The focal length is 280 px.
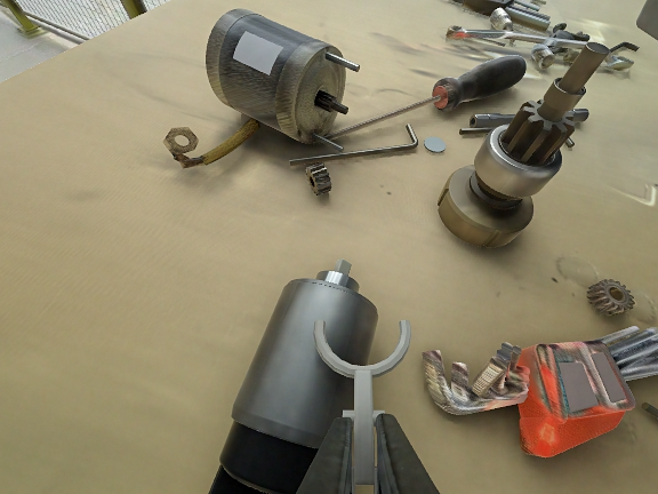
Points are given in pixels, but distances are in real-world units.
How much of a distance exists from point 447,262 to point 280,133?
0.172m

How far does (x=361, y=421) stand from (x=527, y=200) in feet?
0.585

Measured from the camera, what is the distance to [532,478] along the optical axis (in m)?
0.123

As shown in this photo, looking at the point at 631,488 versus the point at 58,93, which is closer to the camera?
the point at 631,488

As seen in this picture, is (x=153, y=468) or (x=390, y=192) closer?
(x=153, y=468)

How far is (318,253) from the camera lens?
0.186 metres

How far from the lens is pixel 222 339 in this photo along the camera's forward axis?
0.524 feet

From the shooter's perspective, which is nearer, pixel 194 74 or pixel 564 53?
pixel 194 74

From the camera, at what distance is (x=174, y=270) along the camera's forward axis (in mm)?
181

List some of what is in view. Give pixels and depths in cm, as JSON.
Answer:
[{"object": "shift fork", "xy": [362, 429], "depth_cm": 8.3}, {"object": "screwdriver", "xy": [503, 68], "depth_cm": 25.2}]

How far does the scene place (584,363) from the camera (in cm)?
12.2

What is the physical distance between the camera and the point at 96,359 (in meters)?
0.157

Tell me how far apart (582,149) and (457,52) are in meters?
0.183

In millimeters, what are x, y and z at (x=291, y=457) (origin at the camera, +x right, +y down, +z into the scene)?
(-11, 69, 94)

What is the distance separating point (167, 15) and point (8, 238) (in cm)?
30.5

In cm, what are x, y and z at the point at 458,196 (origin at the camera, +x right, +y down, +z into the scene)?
(8.9, -3.4, 18.1)

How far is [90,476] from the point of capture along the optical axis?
132 millimetres

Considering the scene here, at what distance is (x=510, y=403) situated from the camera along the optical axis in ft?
0.432
